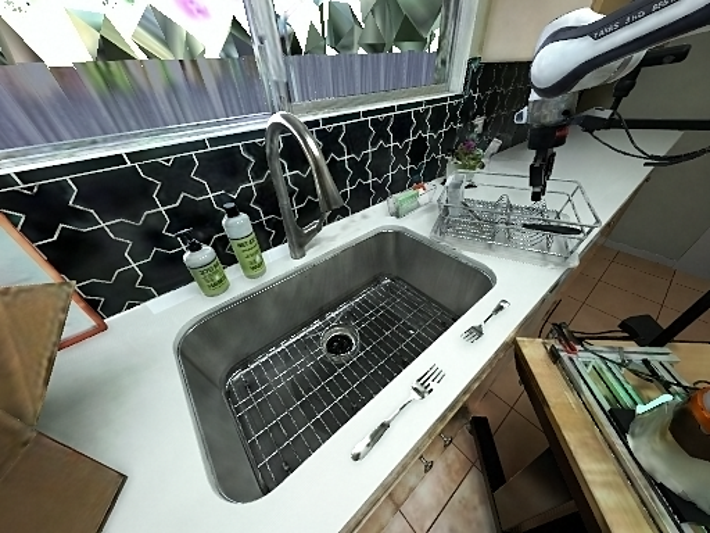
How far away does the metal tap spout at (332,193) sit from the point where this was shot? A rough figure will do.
~45 cm.
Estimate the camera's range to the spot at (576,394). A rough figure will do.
~59 cm.
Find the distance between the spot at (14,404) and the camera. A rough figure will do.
~26 cm.
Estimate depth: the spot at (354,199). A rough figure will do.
~93 cm.
